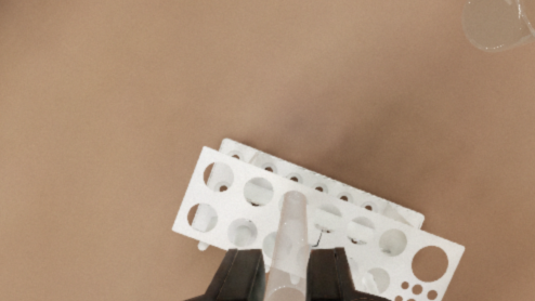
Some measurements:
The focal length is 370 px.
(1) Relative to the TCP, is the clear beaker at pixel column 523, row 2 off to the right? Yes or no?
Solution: Yes
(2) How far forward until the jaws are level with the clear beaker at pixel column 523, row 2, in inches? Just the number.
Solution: 8.7
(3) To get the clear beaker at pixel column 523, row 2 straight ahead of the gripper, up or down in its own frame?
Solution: up
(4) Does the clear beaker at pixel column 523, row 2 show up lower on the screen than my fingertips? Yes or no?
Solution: No
